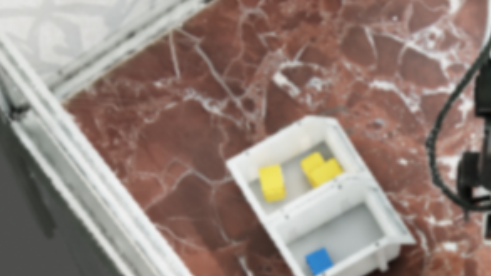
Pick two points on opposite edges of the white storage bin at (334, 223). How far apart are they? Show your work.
Actual span: about 13.5 cm
Edges: (318, 195), (364, 275)
Span in the image = sqrt((364 - 318)^2 + (275 - 195)^2) = 92 px
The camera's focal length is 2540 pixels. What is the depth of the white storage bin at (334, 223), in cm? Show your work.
Distance = focal length * actual span / span in the image = 2540 * 13.5 / 92 = 372.7 cm
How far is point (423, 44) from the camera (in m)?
3.83
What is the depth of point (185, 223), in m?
3.77
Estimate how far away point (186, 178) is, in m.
3.80
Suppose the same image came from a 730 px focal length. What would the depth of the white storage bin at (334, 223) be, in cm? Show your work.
Distance = focal length * actual span / span in the image = 730 * 13.5 / 92 = 107.1 cm
